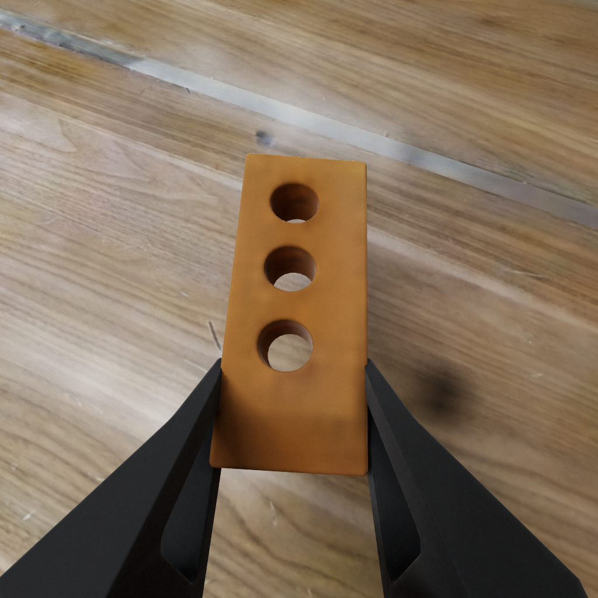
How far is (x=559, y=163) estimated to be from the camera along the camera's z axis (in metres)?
0.266

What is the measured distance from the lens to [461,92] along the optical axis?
0.948ft

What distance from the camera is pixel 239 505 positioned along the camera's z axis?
0.653ft

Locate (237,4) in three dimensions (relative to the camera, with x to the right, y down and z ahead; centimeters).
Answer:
(-6.0, -28.7, 32.4)

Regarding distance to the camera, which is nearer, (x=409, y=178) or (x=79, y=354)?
(x=79, y=354)

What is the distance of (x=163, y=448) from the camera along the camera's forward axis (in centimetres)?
7.8

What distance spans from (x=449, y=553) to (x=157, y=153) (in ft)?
1.006

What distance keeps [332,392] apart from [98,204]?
0.816 feet

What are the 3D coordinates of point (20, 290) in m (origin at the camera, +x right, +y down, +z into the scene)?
(-0.202, -0.006, 0.241)

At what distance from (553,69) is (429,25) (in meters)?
0.118

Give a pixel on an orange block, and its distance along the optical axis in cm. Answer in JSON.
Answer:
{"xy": [303, 430], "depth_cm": 10.7}

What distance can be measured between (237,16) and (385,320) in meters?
0.323

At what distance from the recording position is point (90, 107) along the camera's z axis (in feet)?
0.948

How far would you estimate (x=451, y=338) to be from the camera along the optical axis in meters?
0.227

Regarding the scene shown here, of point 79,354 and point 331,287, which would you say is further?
point 79,354

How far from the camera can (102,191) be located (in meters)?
0.264

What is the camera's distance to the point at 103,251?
249 millimetres

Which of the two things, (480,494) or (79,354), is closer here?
(480,494)
